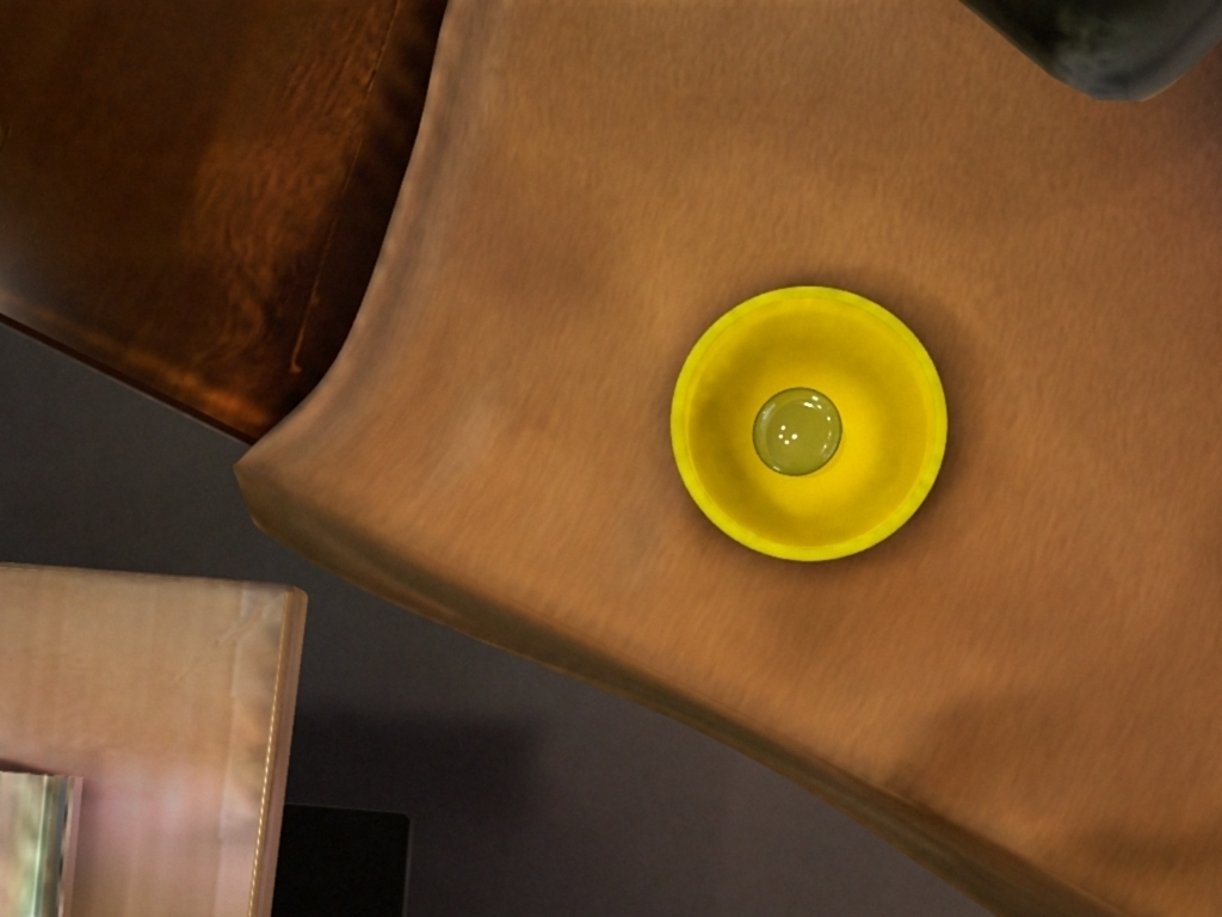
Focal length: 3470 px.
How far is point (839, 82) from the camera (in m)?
0.789
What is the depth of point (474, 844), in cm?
153.7
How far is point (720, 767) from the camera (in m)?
1.536
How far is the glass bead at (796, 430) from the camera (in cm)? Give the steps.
True size ≈ 2.1 cm
Edges: (765, 463), (829, 398)
Size in the image = √((829 - 765)² + (463 - 398)²) = 91 px
Depth = focal length · true size / size in the image = 3470 · 2.1 / 91 = 80.1 cm
